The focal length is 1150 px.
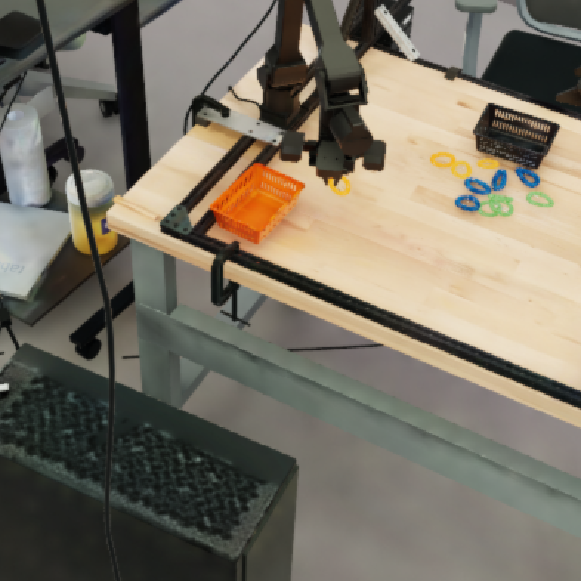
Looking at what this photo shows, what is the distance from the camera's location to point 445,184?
7.339 ft

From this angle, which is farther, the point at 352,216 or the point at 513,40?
the point at 513,40

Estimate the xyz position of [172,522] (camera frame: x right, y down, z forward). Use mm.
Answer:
(-202, 398, 2030)

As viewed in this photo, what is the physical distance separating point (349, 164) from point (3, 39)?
75.9cm

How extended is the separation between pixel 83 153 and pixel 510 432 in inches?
60.46

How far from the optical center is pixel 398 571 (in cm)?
260.6

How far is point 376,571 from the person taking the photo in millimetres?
2604

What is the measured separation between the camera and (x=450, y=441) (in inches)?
84.65

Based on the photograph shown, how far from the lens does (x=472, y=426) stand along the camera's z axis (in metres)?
2.880

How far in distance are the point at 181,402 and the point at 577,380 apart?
3.306ft

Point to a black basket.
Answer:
(532, 157)

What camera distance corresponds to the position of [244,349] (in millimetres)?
2285

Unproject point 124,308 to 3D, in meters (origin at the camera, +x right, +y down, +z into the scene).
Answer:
(-0.425, 0.044, 3.004)

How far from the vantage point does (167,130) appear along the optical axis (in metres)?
3.622

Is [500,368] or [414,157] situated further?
[414,157]

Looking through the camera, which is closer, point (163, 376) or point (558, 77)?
point (163, 376)

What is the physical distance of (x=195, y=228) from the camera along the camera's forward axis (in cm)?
209.8

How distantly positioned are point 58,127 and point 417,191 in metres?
1.728
